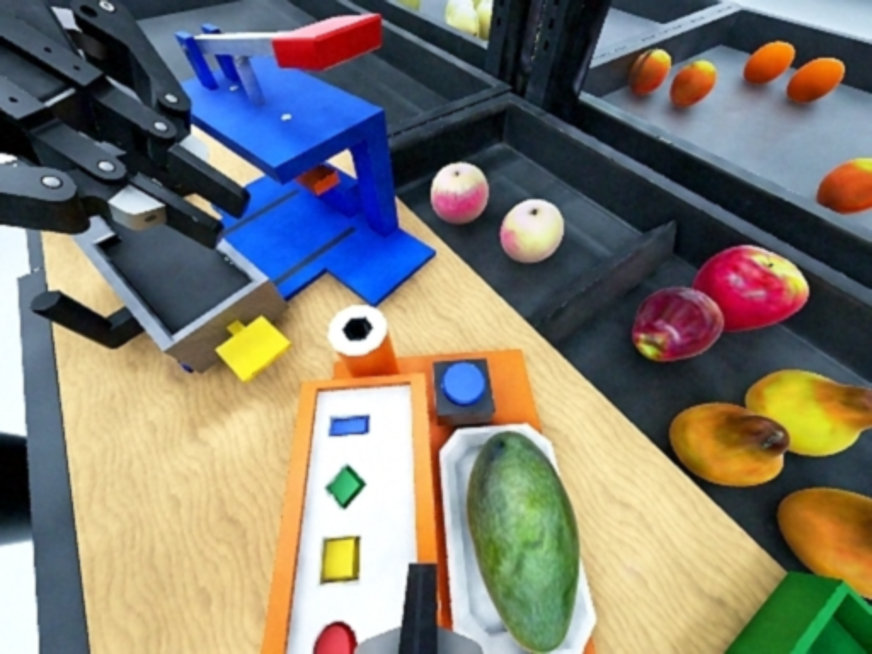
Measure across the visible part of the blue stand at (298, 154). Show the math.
Actual size ~ 25.7 cm
Endpoints: (185, 369), (373, 13)
Size in pixels = sqrt((373 - 185)**2 + (369 - 13)**2) = 403 px
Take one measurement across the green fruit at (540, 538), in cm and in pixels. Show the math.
Actual size ~ 5.5 cm
Endpoints: (475, 554), (578, 529)
Size in pixels = sqrt((578 - 475)**2 + (554 - 529)**2) = 106 px
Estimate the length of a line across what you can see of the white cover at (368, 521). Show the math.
Actual size ~ 5.8 cm
Endpoints: (303, 514), (415, 527)
Size in pixels = sqrt((415 - 303)**2 + (527 - 514)**2) = 113 px
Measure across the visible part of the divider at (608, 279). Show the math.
Actual size ~ 5.1 cm
Endpoints: (598, 265), (621, 297)
Size in pixels = sqrt((621 - 598)**2 + (297 - 265)**2) = 39 px
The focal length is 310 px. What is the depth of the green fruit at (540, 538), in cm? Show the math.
Distance from the camera = focal length * actual size / size in pixels = 310 * 5.5 / 106 = 16.1 cm
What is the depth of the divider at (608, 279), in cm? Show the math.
Distance from the camera = focal length * actual size / size in pixels = 310 * 5.1 / 39 = 40.5 cm
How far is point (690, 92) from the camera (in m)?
0.632
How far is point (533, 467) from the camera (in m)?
0.168
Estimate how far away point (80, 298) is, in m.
0.299
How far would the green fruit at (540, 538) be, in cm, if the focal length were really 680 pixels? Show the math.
Distance from the camera = focal length * actual size / size in pixels = 680 * 5.5 / 106 = 35.3 cm
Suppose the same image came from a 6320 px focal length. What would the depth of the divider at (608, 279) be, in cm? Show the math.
Distance from the camera = focal length * actual size / size in pixels = 6320 * 5.1 / 39 = 826.5 cm
